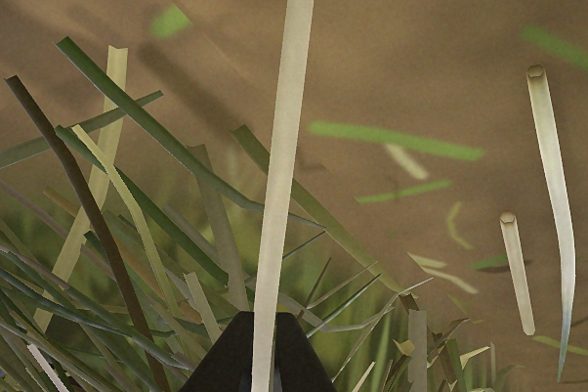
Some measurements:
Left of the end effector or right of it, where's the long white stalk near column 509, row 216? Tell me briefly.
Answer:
Right, I think.
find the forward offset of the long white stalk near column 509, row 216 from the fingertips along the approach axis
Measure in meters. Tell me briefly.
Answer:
Close to 0.077 meters.
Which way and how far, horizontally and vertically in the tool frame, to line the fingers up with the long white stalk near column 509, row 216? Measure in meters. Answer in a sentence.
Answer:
Move the gripper 0.075 meters to the right and 0.018 meters down.
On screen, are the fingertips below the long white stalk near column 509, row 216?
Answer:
Yes.
